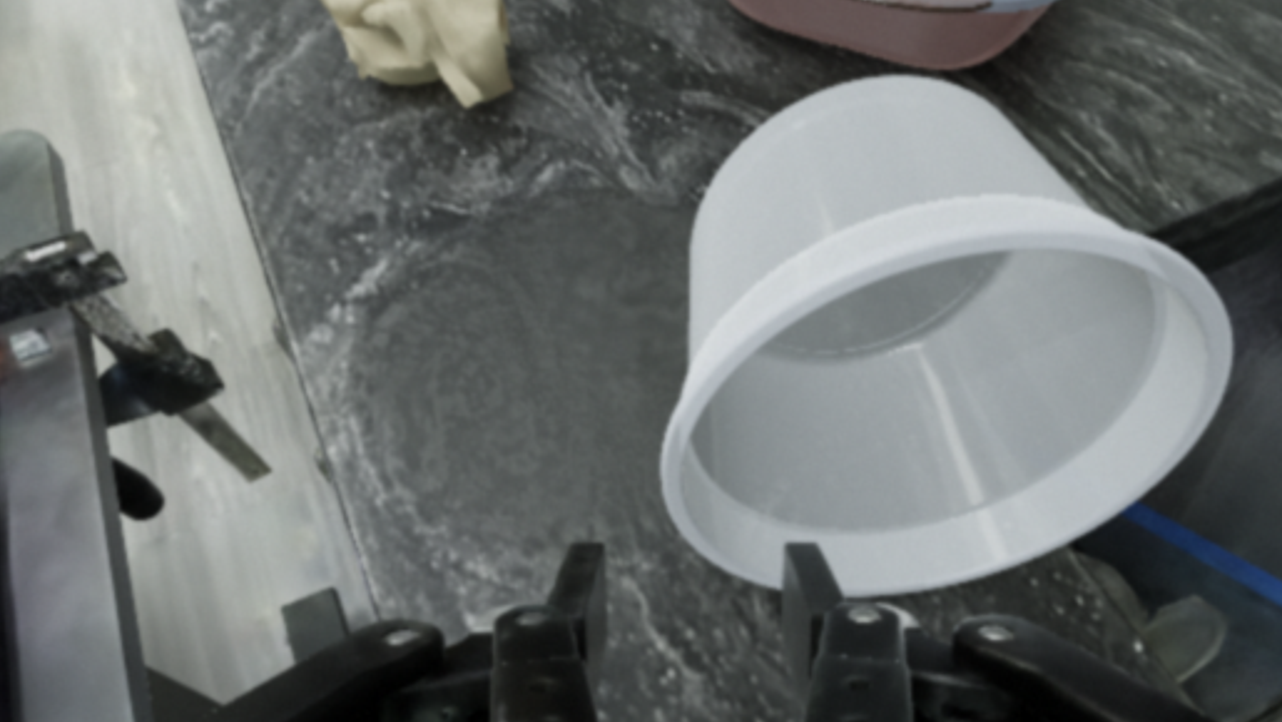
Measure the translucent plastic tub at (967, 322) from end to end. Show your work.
Actual span: about 11.2 cm
Endpoints: (741, 577), (1060, 176)
Span in the image = sqrt((1060 - 741)^2 + (577 - 176)^2) = 512 px
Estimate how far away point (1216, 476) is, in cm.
52.7
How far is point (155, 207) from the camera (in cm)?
147.3
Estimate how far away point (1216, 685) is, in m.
0.59
